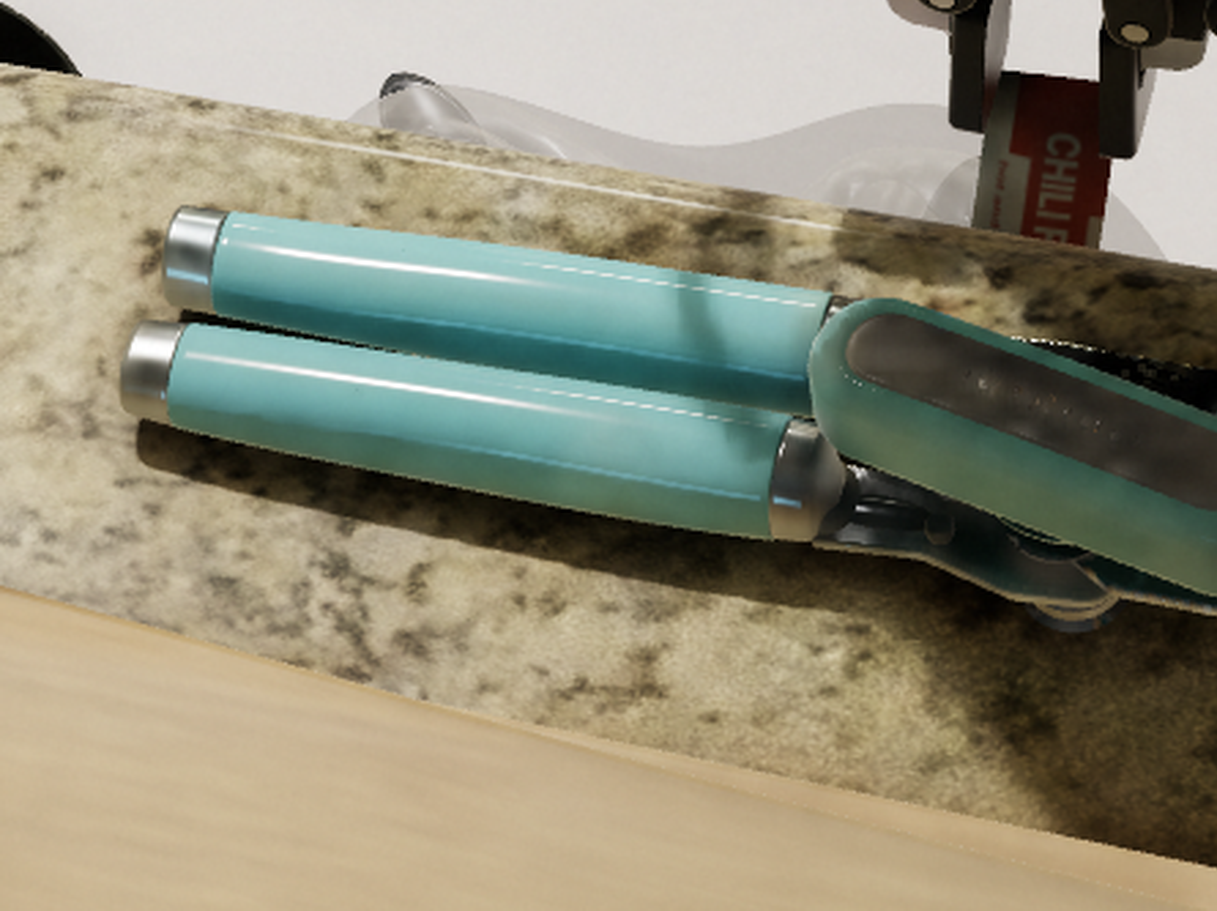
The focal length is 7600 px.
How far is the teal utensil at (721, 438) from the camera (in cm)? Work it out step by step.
True size ≈ 4.7 cm
Endpoints: (702, 530), (756, 281)
Apparent size = √((756 - 702)² + (530 - 281)²) = 255 px
Depth = focal length · true size / apparent size = 7600 · 4.7 / 255 = 140.1 cm
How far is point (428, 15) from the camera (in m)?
1.562
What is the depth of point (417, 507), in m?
1.339
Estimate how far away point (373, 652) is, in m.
1.322
